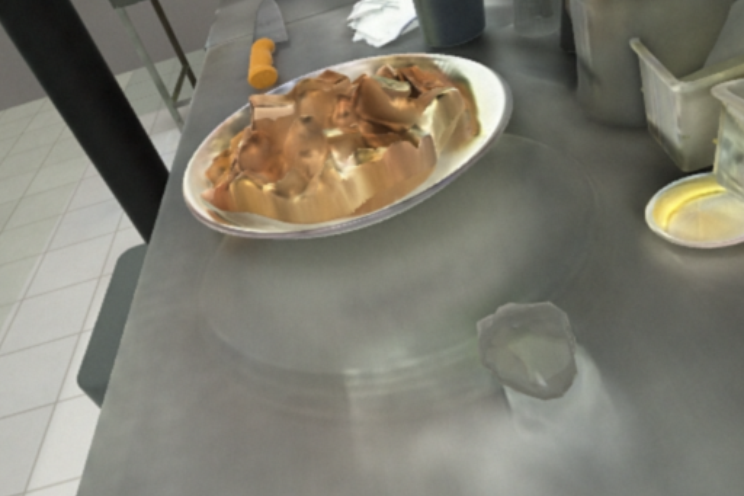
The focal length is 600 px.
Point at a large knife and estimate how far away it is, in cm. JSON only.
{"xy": [262, 72], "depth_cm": 69.3}
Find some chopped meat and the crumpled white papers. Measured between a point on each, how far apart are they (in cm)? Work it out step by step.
Chopped meat: at (388, 168), depth ≈ 41.1 cm
Crumpled white papers: at (381, 21), depth ≈ 72.3 cm
Gap in the image plane ≈ 25.7 cm
Depth gap = 72.3 - 41.1 = 31.2 cm
Distance = √(gap in the image plane² + depth gap²) = √(25.7² + 31.2²) = 40.4 cm
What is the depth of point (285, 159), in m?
0.438
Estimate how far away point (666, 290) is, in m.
0.334
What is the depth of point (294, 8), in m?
0.921
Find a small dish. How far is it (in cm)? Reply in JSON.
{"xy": [698, 213], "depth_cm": 36.3}
